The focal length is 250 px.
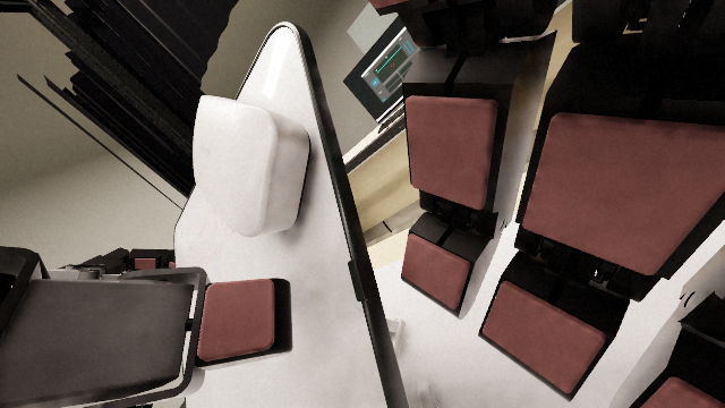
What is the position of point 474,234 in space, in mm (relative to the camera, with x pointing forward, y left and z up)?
(84, -38, -10)

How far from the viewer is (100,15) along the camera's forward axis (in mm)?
1200

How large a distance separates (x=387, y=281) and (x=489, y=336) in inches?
9.97

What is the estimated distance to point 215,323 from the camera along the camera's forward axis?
0.241 ft

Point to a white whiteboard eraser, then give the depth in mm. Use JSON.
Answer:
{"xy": [269, 173], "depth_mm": 96}

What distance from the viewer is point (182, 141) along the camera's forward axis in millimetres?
1342

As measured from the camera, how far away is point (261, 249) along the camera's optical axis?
151mm

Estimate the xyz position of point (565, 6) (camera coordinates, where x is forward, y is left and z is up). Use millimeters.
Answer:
(995, -820, 797)

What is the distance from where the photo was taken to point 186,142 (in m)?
1.333

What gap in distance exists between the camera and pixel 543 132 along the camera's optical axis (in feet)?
0.166

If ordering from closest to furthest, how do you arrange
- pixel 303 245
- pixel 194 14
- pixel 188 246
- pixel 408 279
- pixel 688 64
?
pixel 688 64
pixel 408 279
pixel 303 245
pixel 188 246
pixel 194 14

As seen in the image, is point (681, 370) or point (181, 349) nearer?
point (681, 370)

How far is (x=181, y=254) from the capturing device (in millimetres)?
341

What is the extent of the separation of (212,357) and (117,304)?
0.031 meters

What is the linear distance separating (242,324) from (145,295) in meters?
0.030

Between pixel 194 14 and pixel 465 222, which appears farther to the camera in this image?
pixel 194 14

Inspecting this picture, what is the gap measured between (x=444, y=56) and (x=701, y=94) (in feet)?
0.144

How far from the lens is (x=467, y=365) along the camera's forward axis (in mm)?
177
